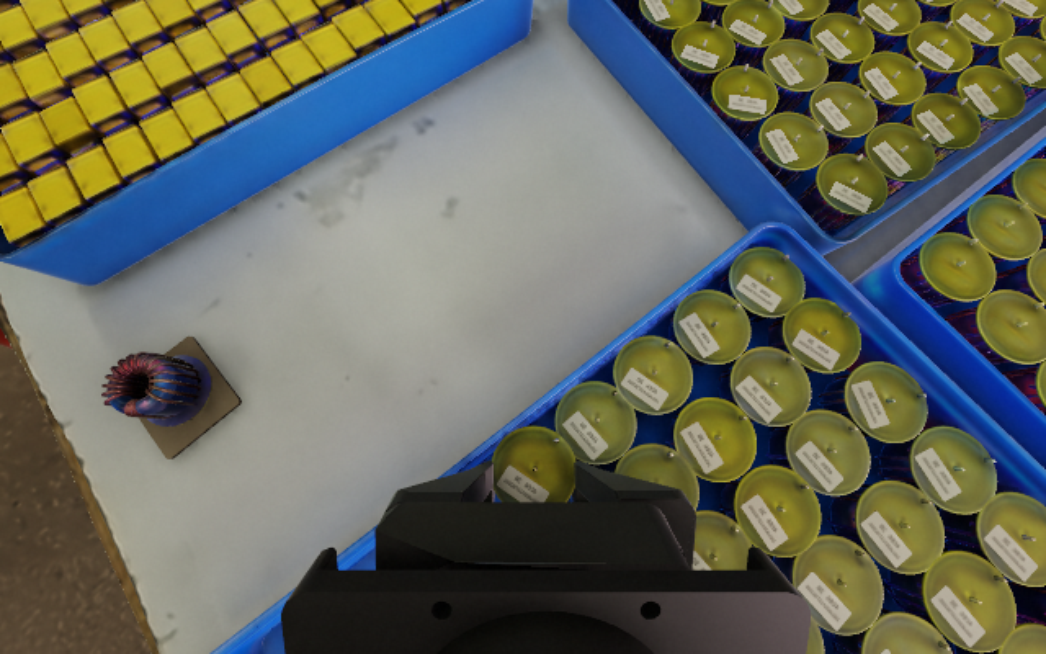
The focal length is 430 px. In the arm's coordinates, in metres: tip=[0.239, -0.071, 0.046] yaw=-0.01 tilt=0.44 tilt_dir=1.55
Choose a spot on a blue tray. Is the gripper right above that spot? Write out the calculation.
Blue tray: pixel (250, 152)
Spot straight below the gripper: (532, 471)
Error right in the picture ~ -0.147 m
Error up in the picture ~ 0.162 m
Picture right, in the arm's axes = (cos(yaw), sin(yaw)) = (cos(-0.01), sin(-0.01)) = (1.000, -0.010)
Picture up, in the arm's axes = (-sin(yaw), cos(yaw)) = (0.010, 1.000)
Move = error right * picture right + error up * picture up = -0.147 * (1.000, -0.010) + 0.162 * (0.010, 1.000) = (-0.145, 0.163) m
Target = tip + move = (0.239, -0.071) + (-0.145, 0.163) = (0.094, 0.092) m
Distance to move = sqrt((-0.145)**2 + 0.163**2) = 0.218 m
Lined up (within 0.02 m)? 0.218 >= 0.02, so no
